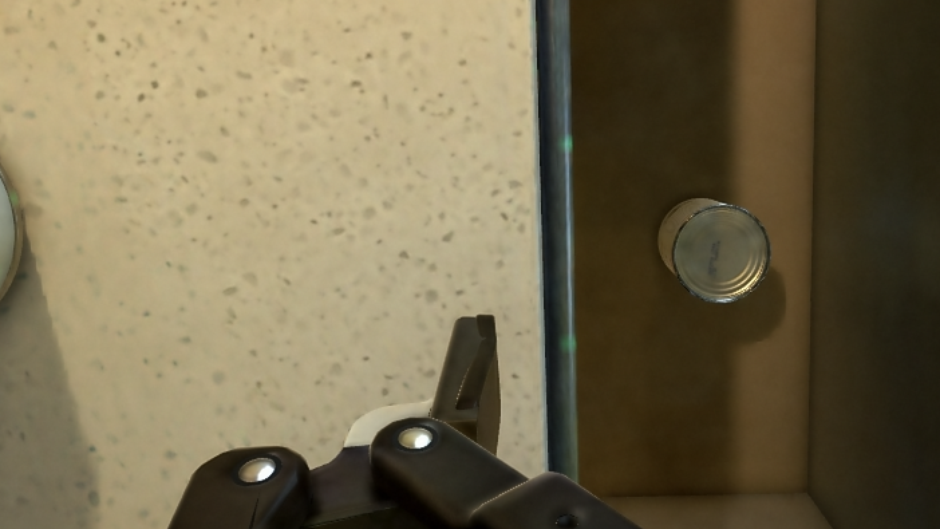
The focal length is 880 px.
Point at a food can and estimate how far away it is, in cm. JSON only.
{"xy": [713, 271], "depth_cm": 66.9}
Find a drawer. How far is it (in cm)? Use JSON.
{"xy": [559, 213], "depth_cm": 35.3}
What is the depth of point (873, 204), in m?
0.62
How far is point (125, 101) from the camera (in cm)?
27.2
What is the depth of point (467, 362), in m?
0.14
